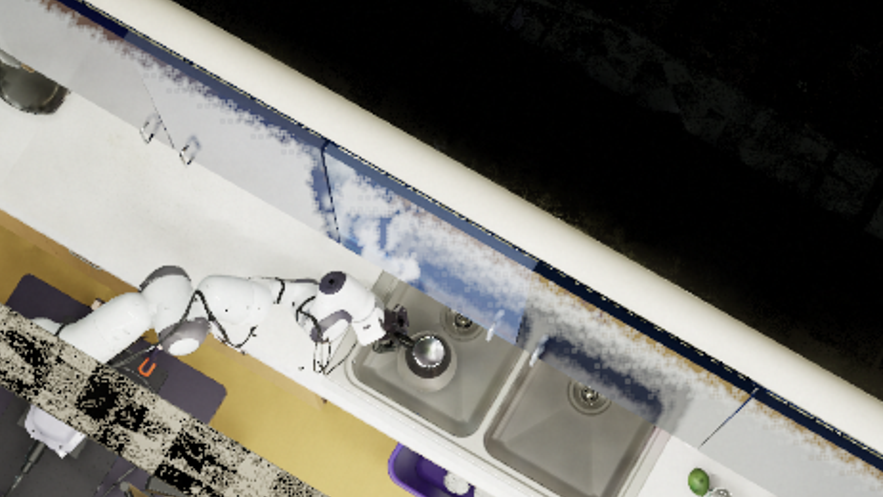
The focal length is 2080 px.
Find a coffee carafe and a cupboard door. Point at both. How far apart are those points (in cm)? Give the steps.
Coffee carafe: pixel (409, 371), depth: about 519.9 cm
Cupboard door: pixel (692, 398), depth: about 409.8 cm
Difference in the image plane: about 59.2 cm
Depth difference = 519.9 - 409.8 = 110.1 cm
Total distance = sqrt(difference in the image plane^2 + depth difference^2) = sqrt(59.2^2 + 110.1^2) = 125.0 cm
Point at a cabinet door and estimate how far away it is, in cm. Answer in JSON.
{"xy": [92, 44], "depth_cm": 413.5}
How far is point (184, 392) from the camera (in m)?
5.199
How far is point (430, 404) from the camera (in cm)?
530.7
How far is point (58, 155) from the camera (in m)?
5.304
